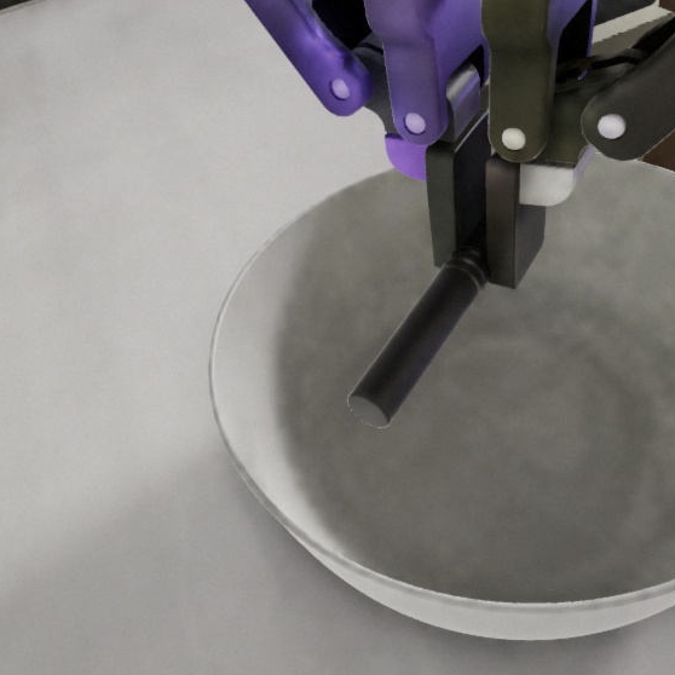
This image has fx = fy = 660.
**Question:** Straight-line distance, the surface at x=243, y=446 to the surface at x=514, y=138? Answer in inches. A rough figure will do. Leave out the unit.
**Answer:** 4

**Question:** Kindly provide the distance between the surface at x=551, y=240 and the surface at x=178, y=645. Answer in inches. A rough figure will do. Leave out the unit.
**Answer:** 8

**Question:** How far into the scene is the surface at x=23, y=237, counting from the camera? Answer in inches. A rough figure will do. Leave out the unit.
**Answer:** 15

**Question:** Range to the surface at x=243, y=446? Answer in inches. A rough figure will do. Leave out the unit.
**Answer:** 7

